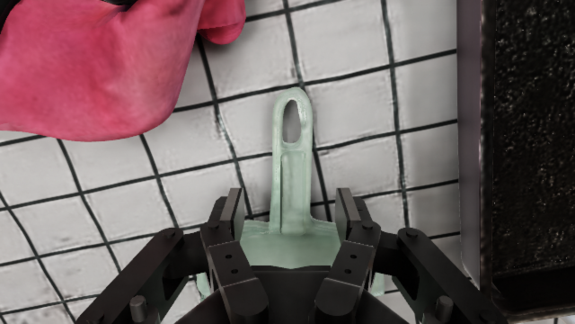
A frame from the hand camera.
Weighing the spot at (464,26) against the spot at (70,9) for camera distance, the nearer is the spot at (70,9).
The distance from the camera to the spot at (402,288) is sixteen centimetres.
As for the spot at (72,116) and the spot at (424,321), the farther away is the spot at (72,116).
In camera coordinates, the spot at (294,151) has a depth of twenty centimetres.
